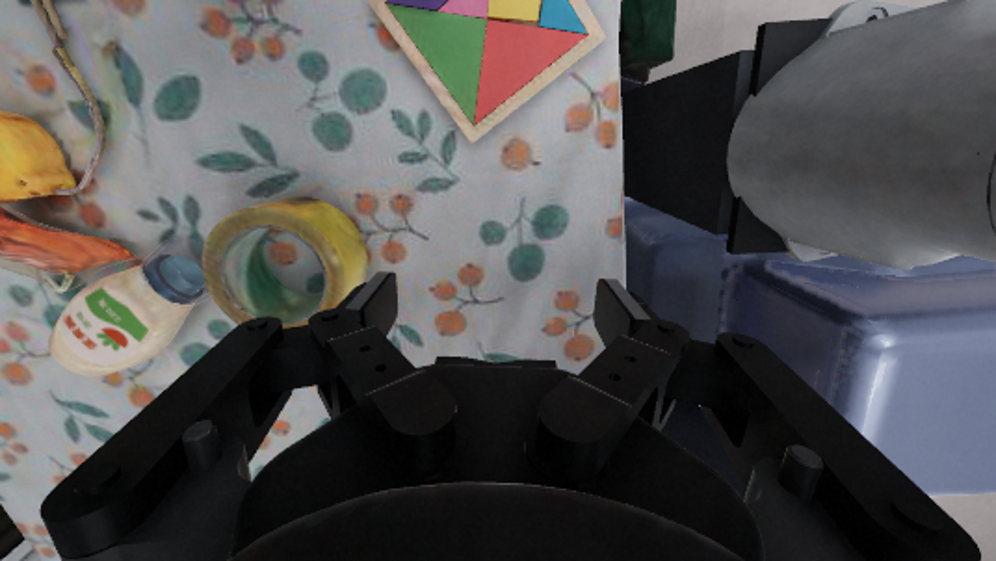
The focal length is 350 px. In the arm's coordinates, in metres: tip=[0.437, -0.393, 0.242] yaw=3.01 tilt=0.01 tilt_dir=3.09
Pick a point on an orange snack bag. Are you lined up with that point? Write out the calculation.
Orange snack bag: pixel (21, 249)
Going straight down, the gripper lands at: (493, 220)
Gap right in the image ~ -0.363 m
Gap up in the image ~ -0.025 m
Image right, in the arm's axes = (cos(yaw), sin(yaw)) = (cos(3.01), sin(3.01)) = (-0.991, 0.131)
Image up, in the arm's axes = (-sin(yaw), cos(yaw)) = (-0.131, -0.991)
Move = gap right * image right + gap up * image up = -0.363 * (-0.991, 0.131) + (-0.025) * (-0.131, -0.991) = (0.363, -0.023) m
Target = tip + move = (0.437, -0.393) + (0.363, -0.023) = (0.800, -0.416) m
Length of the move = sqrt(0.363**2 + (-0.023)**2) = 0.364 m
Lined up (within 0.02 m)? 0.364 >= 0.02, so no
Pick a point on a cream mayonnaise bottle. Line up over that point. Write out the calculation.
Cream mayonnaise bottle: pixel (91, 320)
Going straight down, the gripper lands at: (493, 220)
Gap right in the image ~ -0.319 m
Gap up in the image ~ -0.081 m
Image right, in the arm's axes = (cos(yaw), sin(yaw)) = (cos(3.01), sin(3.01)) = (-0.991, 0.131)
Image up, in the arm's axes = (-sin(yaw), cos(yaw)) = (-0.131, -0.991)
Move = gap right * image right + gap up * image up = -0.319 * (-0.991, 0.131) + (-0.081) * (-0.131, -0.991) = (0.327, 0.038) m
Target = tip + move = (0.437, -0.393) + (0.327, 0.038) = (0.764, -0.355) m
Length of the move = sqrt(0.327**2 + 0.038**2) = 0.329 m
Lined up already (within 0.02 m)? 0.329 >= 0.02, so no
